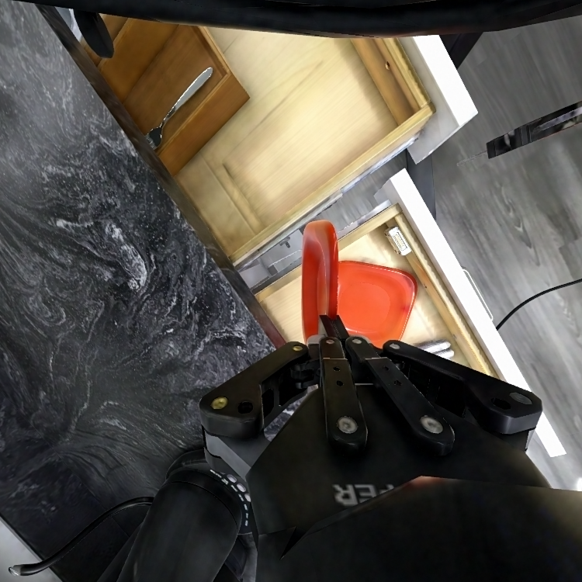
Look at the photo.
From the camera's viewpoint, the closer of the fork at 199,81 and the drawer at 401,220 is the drawer.
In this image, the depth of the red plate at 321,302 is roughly 0.25 m.
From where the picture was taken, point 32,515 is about 0.44 m away.
